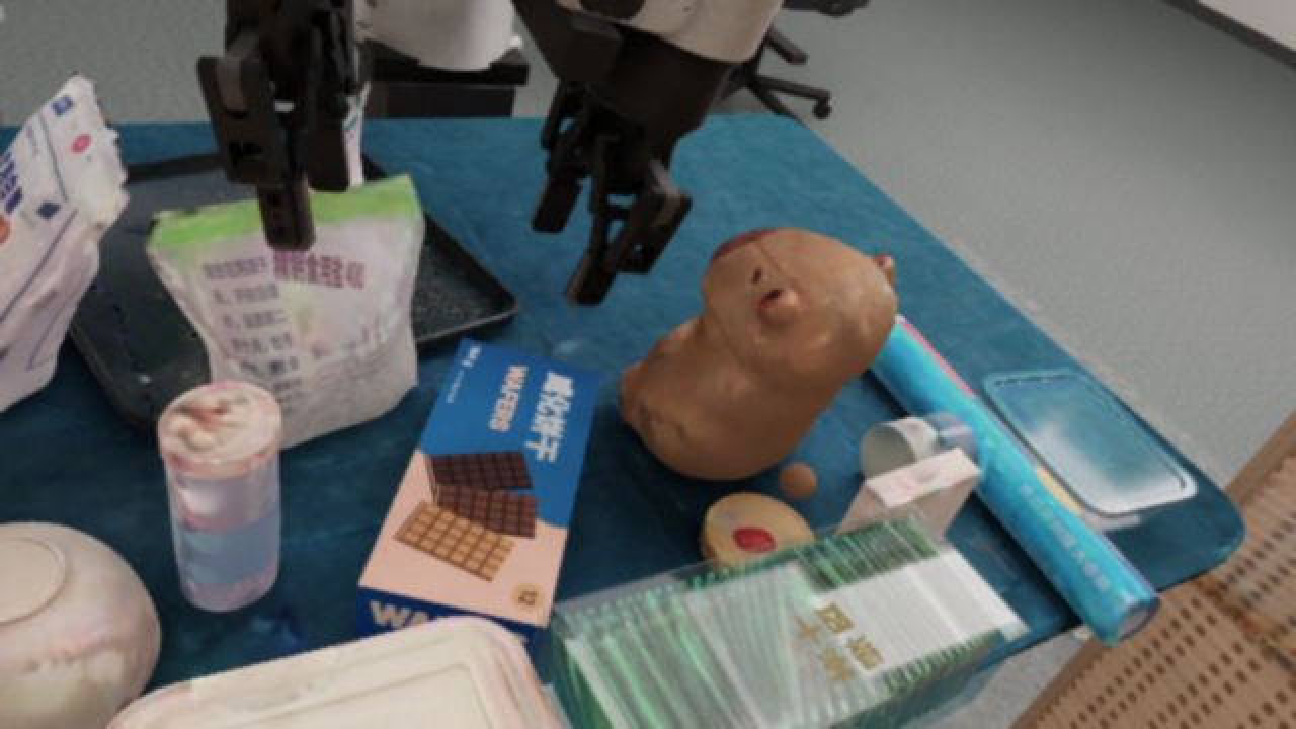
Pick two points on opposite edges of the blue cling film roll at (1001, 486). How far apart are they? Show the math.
True size: about 4.7 cm
Edges: (984, 502), (1034, 459)
Apparent size = sqrt((1034 - 984)^2 + (502 - 459)^2) = 66 px
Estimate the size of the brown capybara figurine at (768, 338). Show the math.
True size: about 18.1 cm
Edges: (670, 467), (843, 243)
Apparent size = sqrt((843 - 670)^2 + (467 - 243)^2) = 283 px
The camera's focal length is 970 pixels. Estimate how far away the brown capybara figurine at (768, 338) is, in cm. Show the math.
Depth = focal length * true size / apparent size = 970 * 18.1 / 283 = 62.0 cm
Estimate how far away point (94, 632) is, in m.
0.435
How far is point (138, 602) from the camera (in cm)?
46.7
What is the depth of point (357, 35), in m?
1.028
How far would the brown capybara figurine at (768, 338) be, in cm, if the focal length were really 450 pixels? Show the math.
Depth = focal length * true size / apparent size = 450 * 18.1 / 283 = 28.8 cm
